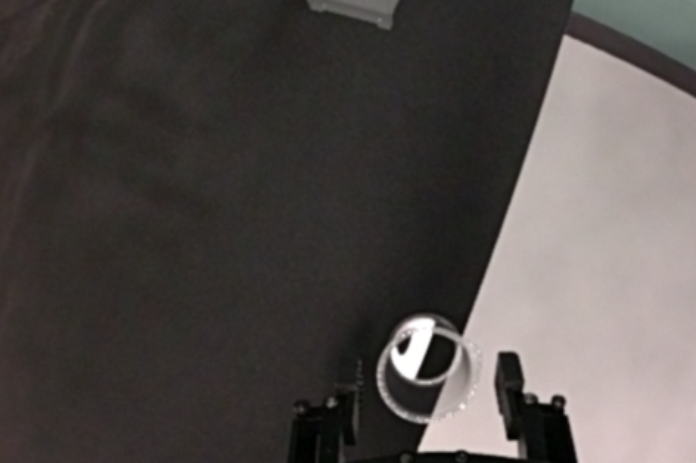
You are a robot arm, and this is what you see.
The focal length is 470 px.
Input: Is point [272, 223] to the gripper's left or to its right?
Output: Left, no doubt.
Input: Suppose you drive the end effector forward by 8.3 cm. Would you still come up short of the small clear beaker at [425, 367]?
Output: No
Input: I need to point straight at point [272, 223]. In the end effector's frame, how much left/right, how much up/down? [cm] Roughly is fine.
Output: You'd move 7 cm left and 4 cm up.
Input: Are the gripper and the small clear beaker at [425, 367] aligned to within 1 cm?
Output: No
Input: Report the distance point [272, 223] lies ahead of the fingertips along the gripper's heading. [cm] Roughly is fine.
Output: 7 cm ahead.
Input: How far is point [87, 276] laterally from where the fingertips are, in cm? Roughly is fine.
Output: 19 cm left, approximately.
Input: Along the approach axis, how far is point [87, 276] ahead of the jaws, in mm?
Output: 55 mm forward.
